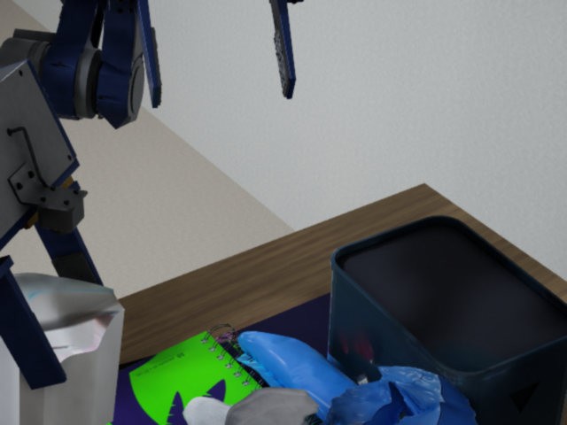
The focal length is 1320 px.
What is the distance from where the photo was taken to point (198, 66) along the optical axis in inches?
111.83

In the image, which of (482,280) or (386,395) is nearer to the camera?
(386,395)

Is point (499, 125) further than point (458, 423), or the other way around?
point (499, 125)

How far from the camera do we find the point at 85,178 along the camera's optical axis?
2.86m

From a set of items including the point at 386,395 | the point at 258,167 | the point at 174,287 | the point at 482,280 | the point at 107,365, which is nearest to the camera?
the point at 107,365

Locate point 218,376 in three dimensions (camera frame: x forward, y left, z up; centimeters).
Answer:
(112.8, 5.6, -14.1)

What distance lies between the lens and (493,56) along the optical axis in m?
2.04

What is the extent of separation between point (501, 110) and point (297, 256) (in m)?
0.81

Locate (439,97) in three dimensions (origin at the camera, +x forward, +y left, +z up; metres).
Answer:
(2.180, -0.259, 0.190)

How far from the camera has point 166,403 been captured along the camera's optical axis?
3.616ft

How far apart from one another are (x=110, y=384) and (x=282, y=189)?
1.79m

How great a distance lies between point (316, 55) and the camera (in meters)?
2.45

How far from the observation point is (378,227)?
1.39 metres

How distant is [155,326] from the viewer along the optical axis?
48.93 inches

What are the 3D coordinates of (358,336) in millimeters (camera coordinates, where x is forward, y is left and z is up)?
(1078, -61, -101)

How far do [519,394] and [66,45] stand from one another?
491 millimetres

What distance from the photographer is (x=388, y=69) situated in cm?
227.4

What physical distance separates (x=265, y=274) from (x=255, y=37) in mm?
1356

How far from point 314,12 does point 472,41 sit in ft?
1.40

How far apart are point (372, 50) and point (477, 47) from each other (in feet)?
0.91

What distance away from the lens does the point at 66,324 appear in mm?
889

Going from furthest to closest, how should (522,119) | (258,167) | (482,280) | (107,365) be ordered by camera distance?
(258,167) → (522,119) → (482,280) → (107,365)

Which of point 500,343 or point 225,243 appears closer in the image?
point 500,343
